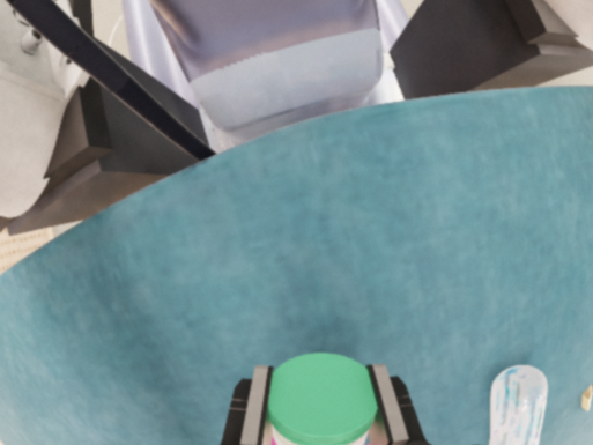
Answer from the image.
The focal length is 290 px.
Horizontal and vertical move so the jaws point at the clear water bottle at pixel (x=520, y=429) in cm? Tell me briefly. It needs 16.8 centimeters to the right and 10.2 centimeters down.
How much more must the gripper move forward for its fingers to be level with the clear water bottle at pixel (x=520, y=429) in cm? Tell me briefly. 1.4 centimeters or so.
